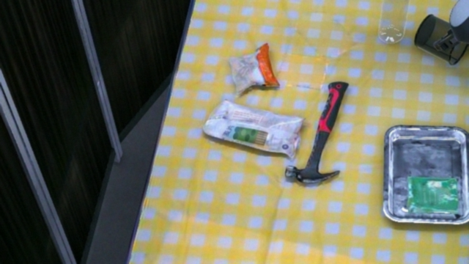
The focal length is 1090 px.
the green flat packet located at (422, 189) real width:
0.10 metres
the clear bottle located at (390, 21) distance to camera:
2.48 metres
est. length of the white printed bag located at (270, 126):
0.21 metres
